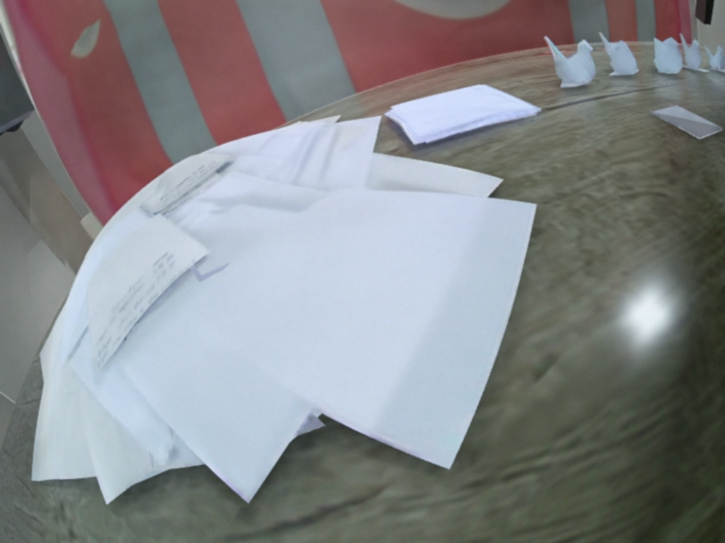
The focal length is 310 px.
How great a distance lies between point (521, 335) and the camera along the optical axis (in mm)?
77

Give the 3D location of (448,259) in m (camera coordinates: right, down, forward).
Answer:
(0.028, -0.004, 0.099)

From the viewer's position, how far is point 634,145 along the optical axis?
4.38 inches

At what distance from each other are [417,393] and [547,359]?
0.04 meters

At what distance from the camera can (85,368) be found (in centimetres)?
10.1

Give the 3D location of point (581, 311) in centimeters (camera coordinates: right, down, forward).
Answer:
(6.2, 1.1, 7.3)

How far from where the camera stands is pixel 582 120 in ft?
0.47

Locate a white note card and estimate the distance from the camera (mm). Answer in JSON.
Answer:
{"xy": [168, 183], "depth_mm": 210}

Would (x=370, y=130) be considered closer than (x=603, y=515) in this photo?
No

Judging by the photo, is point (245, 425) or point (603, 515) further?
point (245, 425)

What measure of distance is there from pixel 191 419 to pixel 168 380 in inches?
0.68

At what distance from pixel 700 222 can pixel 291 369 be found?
0.520 ft

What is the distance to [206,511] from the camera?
0.07 m

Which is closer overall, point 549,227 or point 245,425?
point 245,425

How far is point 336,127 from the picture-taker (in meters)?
0.23

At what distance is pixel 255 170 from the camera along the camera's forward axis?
0.19 m

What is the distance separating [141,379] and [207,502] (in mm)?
50

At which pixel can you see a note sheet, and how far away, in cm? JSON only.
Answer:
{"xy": [119, 292], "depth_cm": 12.0}

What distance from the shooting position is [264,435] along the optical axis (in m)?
0.07
